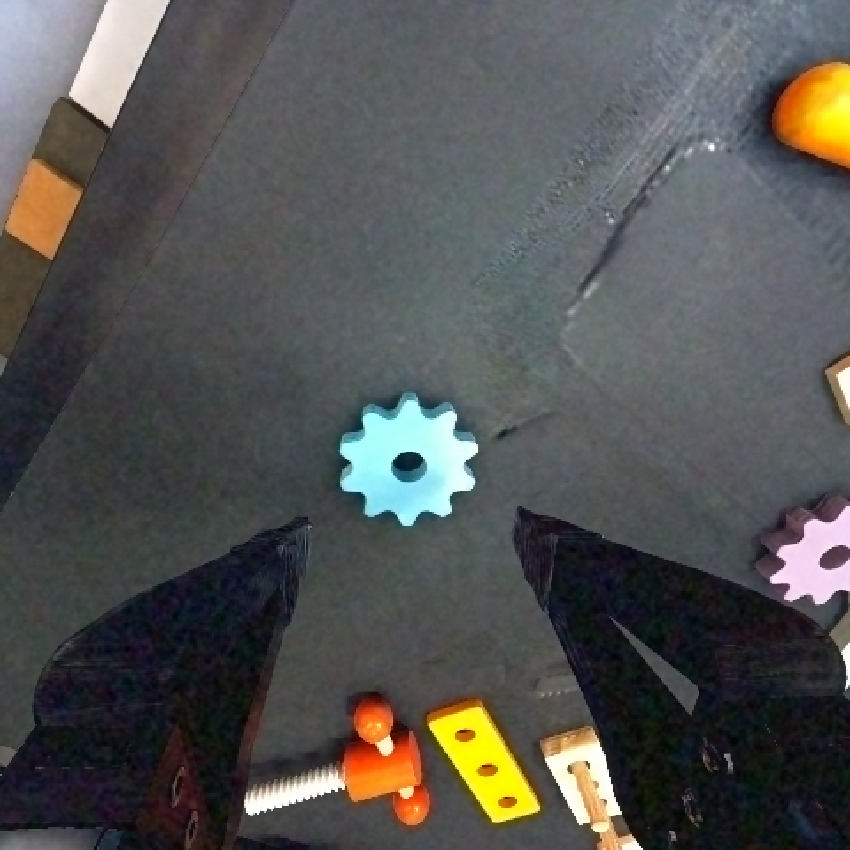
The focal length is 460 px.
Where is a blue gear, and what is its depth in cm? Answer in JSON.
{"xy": [385, 482], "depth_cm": 17.7}
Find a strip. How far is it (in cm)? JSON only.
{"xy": [471, 742], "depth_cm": 25.2}
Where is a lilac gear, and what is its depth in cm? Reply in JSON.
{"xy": [849, 548], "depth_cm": 19.8}
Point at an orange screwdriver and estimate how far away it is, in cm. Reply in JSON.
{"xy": [833, 114], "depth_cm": 12.3}
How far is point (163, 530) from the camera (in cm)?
19.4
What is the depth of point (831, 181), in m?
0.148
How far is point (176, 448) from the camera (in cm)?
17.9
